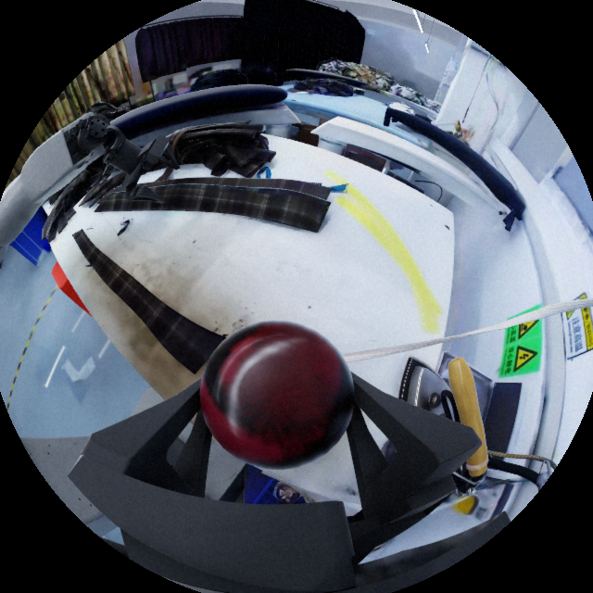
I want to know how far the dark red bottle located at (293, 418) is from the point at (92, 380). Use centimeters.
157.7

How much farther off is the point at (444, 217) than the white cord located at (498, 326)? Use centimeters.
37.2

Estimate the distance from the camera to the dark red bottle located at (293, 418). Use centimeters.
6.7

